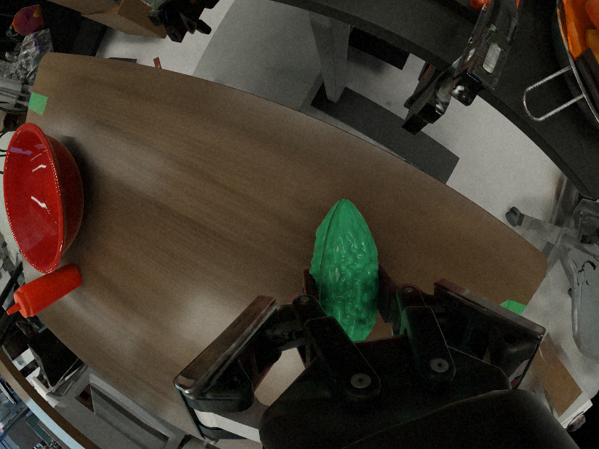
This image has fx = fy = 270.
Q: Please give the three-axis offset from the jaws to the red squeeze bottle near <36, 300>. Report lengths in inches. A rough figure will do. Format: JSON Use signs: + is right and down and forward.
A: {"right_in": -12, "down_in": 2, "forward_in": 0}
